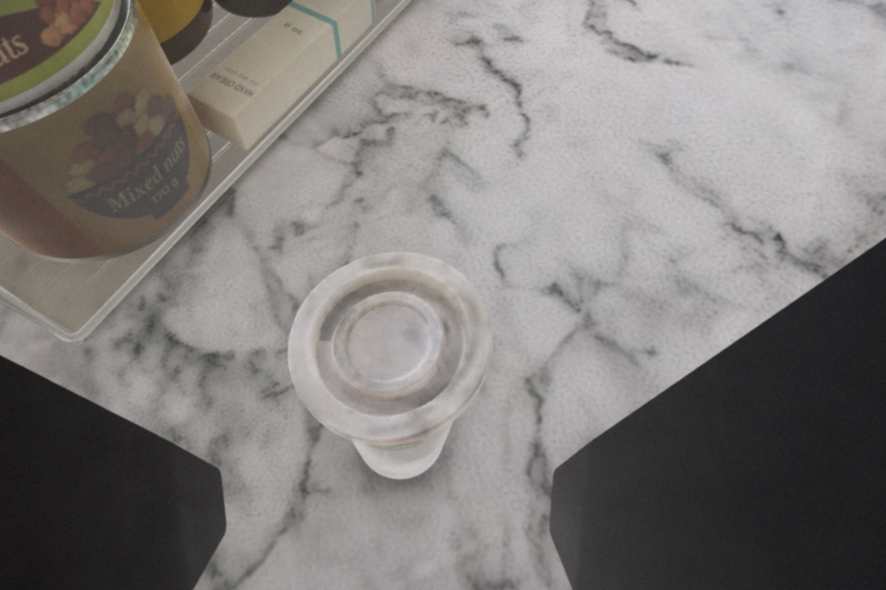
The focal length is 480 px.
The left-right offset of the point at x=776, y=59 with respect to the end effector is 7.1 in to the right.
Only counting the approach direction, the point at x=776, y=59 is forward of the fingertip plane by 7.4 in.
